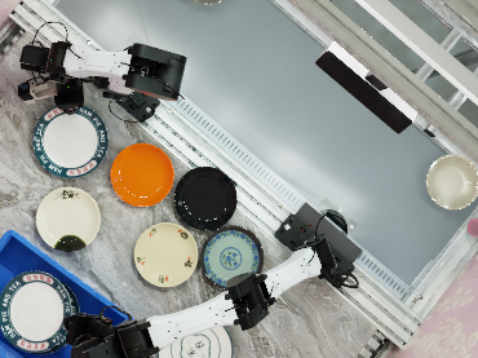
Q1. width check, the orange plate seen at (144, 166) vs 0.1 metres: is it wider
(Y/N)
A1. Y

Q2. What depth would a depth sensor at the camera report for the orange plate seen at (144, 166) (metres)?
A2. 2.2 metres

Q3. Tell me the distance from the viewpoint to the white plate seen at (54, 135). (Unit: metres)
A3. 2.2 metres

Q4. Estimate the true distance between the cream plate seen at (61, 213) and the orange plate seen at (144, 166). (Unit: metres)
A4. 0.2 metres

